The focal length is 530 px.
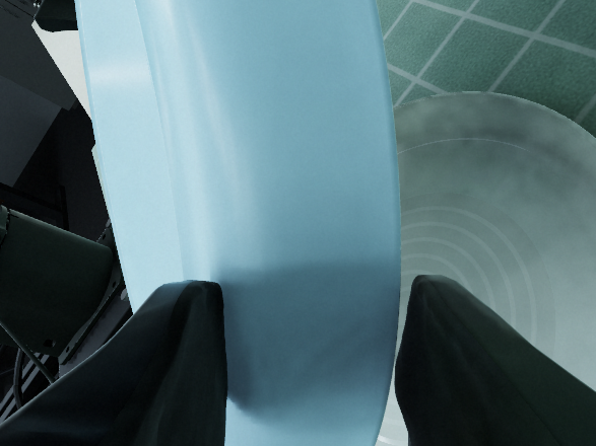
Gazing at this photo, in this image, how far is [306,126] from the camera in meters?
0.062

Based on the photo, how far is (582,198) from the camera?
0.576ft

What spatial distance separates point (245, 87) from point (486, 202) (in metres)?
0.161

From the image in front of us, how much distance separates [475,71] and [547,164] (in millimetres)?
81

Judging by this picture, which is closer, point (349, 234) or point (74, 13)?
point (349, 234)

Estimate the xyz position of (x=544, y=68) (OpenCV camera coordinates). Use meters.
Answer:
(0.103, -0.065, 0.224)

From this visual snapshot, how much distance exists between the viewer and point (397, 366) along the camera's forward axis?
67 millimetres

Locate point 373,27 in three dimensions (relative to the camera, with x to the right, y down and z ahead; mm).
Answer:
(9, -22, 61)

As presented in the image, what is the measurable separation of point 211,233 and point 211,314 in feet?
0.035

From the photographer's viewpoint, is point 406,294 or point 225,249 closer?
point 225,249

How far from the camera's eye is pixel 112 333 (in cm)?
40.4

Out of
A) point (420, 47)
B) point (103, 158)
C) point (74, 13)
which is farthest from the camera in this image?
point (74, 13)

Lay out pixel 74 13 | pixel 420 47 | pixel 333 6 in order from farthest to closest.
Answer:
1. pixel 74 13
2. pixel 420 47
3. pixel 333 6

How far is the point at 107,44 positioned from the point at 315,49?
86mm

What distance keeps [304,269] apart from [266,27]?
0.029 metres

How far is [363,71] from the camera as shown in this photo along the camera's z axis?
0.202 ft

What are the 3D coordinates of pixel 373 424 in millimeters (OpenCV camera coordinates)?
(11, 29, 78)

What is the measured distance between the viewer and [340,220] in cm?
6.4

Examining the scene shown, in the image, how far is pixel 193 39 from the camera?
0.210ft

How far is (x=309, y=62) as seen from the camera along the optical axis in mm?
61

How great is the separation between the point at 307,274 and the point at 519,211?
14.7 centimetres

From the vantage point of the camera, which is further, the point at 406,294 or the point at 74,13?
the point at 74,13

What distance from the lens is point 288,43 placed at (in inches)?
2.40
